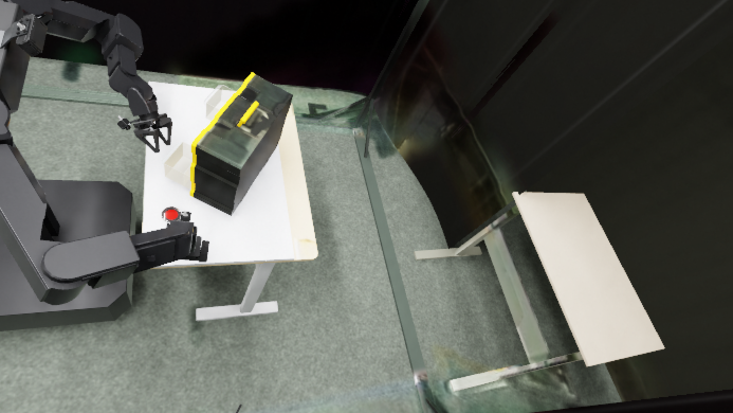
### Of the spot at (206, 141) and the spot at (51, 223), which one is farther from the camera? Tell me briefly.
Probably the spot at (51, 223).

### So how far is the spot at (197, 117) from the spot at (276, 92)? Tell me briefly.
It's about 1.4 ft.

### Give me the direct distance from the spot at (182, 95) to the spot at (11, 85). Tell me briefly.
About 2.5 ft apart.

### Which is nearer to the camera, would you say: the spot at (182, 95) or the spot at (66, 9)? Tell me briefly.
The spot at (66, 9) is closer.

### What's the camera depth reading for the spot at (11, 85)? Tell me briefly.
Roughly 2.9 ft.

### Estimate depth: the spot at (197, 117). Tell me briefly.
That's 5.2 ft.

